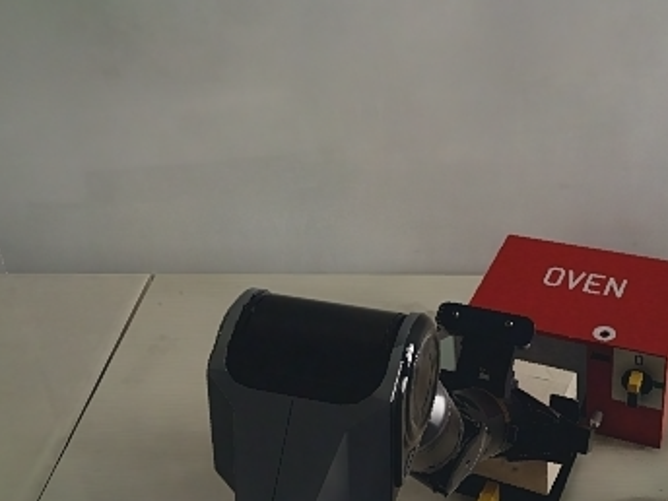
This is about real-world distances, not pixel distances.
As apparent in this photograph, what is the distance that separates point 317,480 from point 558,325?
55.4 cm

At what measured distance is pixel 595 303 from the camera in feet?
3.141

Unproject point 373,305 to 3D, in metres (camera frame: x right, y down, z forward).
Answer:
(0.047, 0.065, 1.188)

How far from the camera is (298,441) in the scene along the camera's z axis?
43.7cm

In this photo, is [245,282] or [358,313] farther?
[245,282]

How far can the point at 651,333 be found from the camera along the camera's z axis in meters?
0.914

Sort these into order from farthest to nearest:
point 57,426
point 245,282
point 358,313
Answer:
point 245,282 > point 57,426 > point 358,313

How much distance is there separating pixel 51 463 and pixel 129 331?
205 millimetres

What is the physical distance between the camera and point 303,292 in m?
1.227

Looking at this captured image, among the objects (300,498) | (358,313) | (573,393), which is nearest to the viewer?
(300,498)

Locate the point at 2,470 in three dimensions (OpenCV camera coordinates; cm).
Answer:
(-34.4, 22.9, 105.2)

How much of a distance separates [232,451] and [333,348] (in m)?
0.068

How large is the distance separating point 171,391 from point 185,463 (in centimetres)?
11.2

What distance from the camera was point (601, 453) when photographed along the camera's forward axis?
960 mm

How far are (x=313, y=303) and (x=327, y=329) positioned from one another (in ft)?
0.070

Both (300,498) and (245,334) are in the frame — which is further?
(245,334)

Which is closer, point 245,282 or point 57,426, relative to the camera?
point 57,426

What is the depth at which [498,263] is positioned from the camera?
1.029 meters

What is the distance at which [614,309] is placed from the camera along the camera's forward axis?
94.7cm

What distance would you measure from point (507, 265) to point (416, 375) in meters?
0.594

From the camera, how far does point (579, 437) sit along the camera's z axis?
0.801 metres

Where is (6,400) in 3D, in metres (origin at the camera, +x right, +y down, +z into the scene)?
(-0.368, 0.169, 1.138)

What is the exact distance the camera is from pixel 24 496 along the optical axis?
3.348 ft
